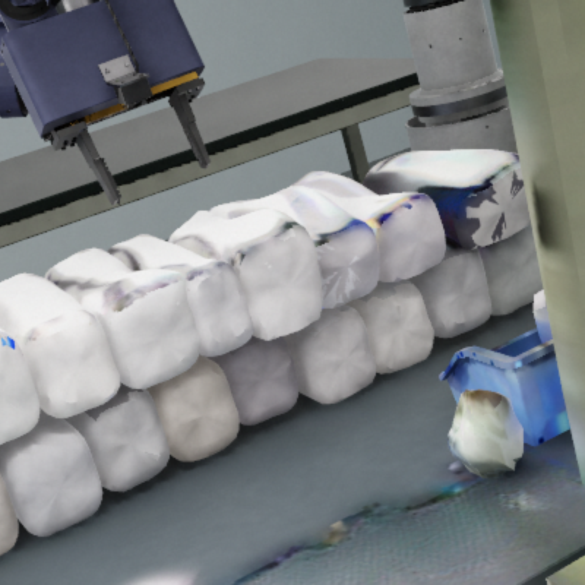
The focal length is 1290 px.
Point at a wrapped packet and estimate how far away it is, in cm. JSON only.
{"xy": [132, 316], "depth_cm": 92.6}
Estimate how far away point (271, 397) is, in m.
1.006
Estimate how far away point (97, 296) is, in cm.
95.1
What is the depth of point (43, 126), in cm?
106.3
